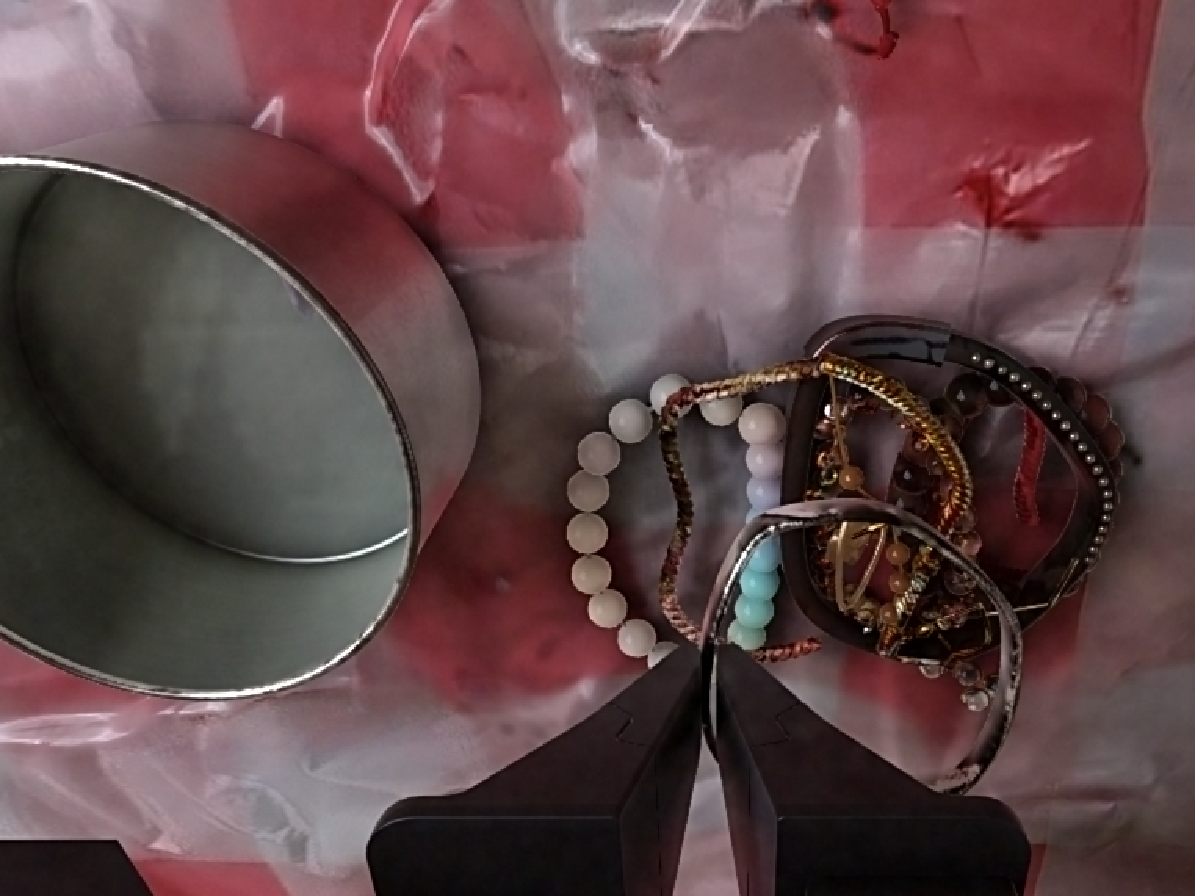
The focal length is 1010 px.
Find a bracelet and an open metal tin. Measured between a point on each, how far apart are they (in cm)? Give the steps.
Bracelet: pixel (973, 697), depth ~ 24.2 cm
Open metal tin: pixel (234, 439), depth ~ 22.4 cm
Difference across the image ~ 17.8 cm
Depth difference = 24.2 - 22.4 = 1.8 cm
Total distance = sqrt(difference across the image**2 + depth difference**2) = sqrt(17.8**2 + 1.8**2) = 17.9 cm
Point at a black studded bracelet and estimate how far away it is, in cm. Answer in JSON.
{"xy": [1093, 494], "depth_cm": 20.8}
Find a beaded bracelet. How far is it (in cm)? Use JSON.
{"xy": [599, 455], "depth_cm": 21.5}
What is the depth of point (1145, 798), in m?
0.274
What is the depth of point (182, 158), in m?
0.164
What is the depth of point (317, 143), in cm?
19.5
